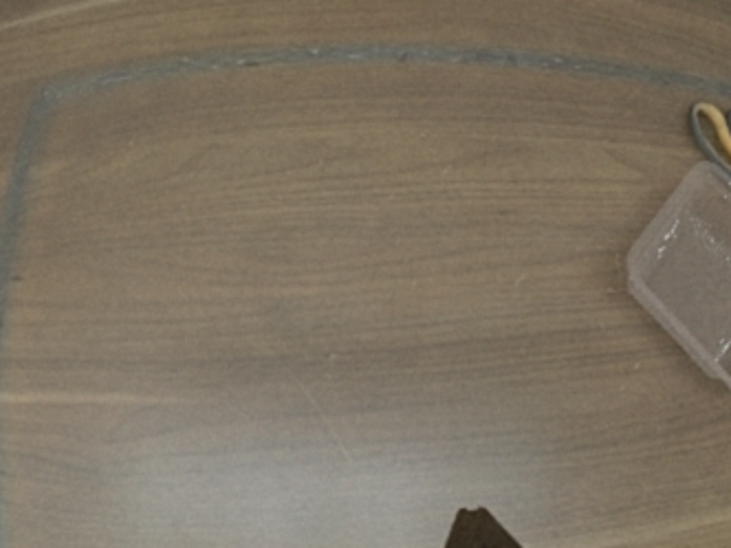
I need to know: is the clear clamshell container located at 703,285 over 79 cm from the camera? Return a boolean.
false

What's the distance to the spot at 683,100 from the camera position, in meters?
around 0.379 m

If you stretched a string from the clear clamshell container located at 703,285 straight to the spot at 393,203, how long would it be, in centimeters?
around 22.9 cm

